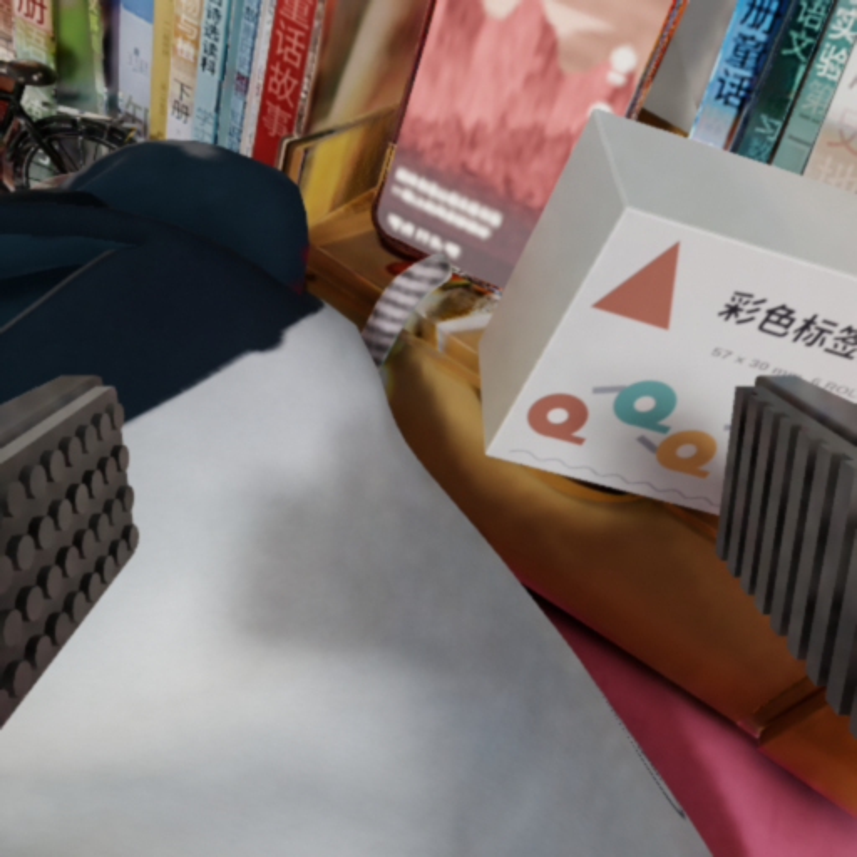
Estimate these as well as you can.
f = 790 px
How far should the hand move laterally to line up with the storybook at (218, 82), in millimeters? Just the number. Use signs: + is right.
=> -81
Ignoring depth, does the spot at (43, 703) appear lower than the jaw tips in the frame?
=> yes
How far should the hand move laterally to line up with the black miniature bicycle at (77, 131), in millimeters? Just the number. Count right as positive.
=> -148
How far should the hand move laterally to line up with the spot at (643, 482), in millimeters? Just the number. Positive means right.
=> +67
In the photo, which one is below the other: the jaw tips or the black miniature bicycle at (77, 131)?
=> the jaw tips
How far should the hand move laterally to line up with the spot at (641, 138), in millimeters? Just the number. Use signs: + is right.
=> +57
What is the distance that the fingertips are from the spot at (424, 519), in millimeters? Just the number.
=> 105
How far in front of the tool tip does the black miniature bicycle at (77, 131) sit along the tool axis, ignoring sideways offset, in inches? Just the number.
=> 10.2
